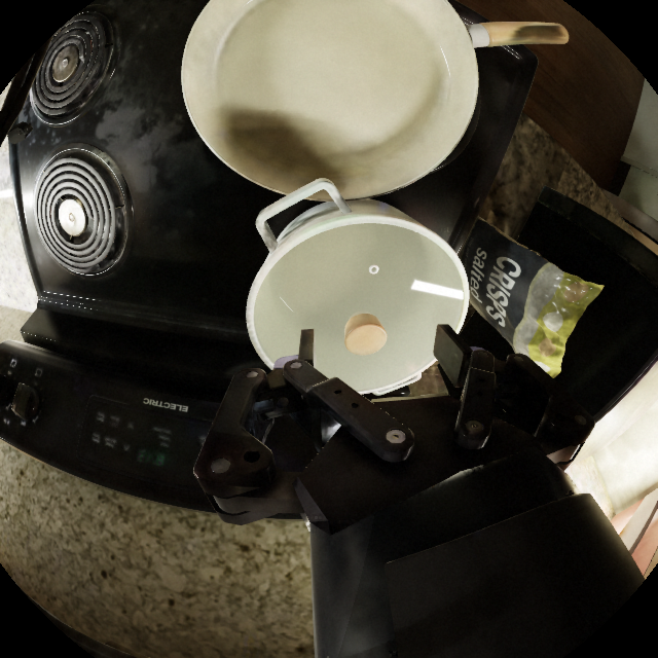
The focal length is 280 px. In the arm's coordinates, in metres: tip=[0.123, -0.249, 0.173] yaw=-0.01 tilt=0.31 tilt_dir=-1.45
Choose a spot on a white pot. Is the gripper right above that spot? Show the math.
White pot: at (321, 211)
Spot straight below the gripper: (352, 261)
Gap right in the picture ≈ -0.024 m
Gap up in the picture ≈ 0.032 m
Picture right, in the arm's axes = (cos(yaw), sin(yaw)) = (cos(-0.01), sin(-0.01)) = (1.000, -0.010)
Picture up, in the arm's axes = (-sin(yaw), cos(yaw)) = (0.010, 1.000)
Move = gap right × picture right + gap up × picture up = -0.024 × (1.000, -0.010) + 0.032 × (0.010, 1.000) = (-0.024, 0.032) m
Goal = tip + move = (0.123, -0.249) + (-0.024, 0.032) = (0.099, -0.217) m
Distance to move = √((-0.024)² + 0.032²) = 0.040 m
Lined up (within 0.02 m)? 0.040 ≥ 0.02, so no
